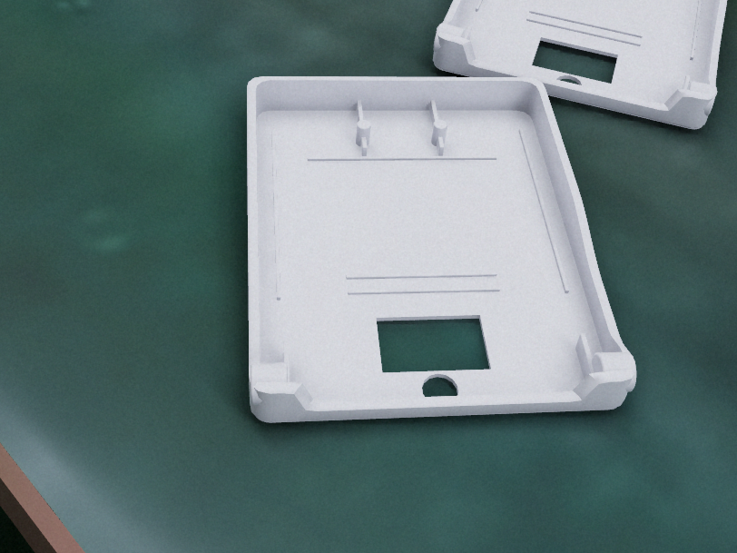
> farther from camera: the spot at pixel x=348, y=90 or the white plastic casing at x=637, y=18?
The white plastic casing at x=637, y=18, by depth.
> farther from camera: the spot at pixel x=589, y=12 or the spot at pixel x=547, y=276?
The spot at pixel x=589, y=12, by depth.
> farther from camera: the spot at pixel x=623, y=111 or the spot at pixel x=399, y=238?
The spot at pixel x=623, y=111, by depth.
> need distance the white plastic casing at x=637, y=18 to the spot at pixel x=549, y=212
~8.3 cm
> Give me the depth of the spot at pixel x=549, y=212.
Roughly 21.7 cm from the viewpoint.
